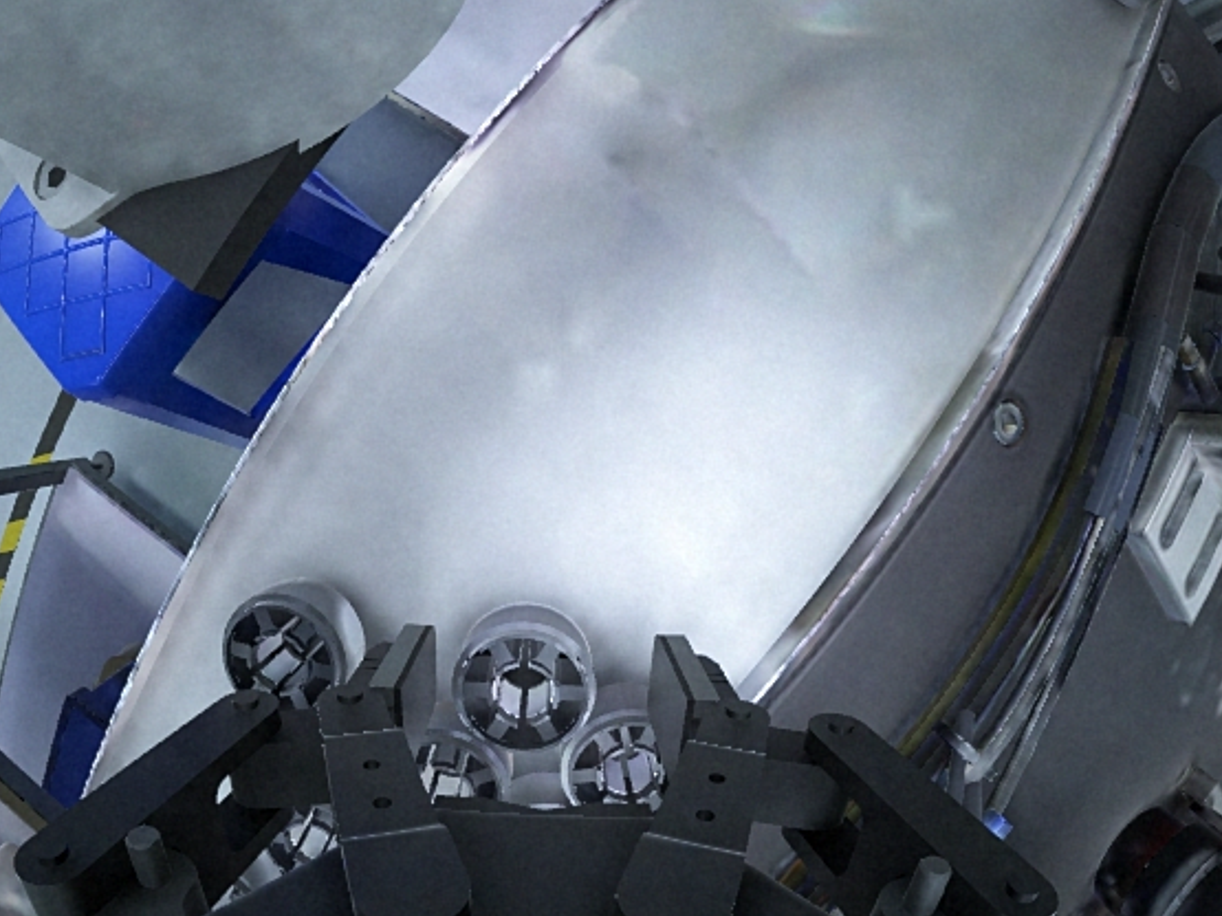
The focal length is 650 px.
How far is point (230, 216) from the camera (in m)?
0.140
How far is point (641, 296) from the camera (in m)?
0.158
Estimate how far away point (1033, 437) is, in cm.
14.7
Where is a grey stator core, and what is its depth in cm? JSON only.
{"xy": [472, 692], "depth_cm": 15.7}
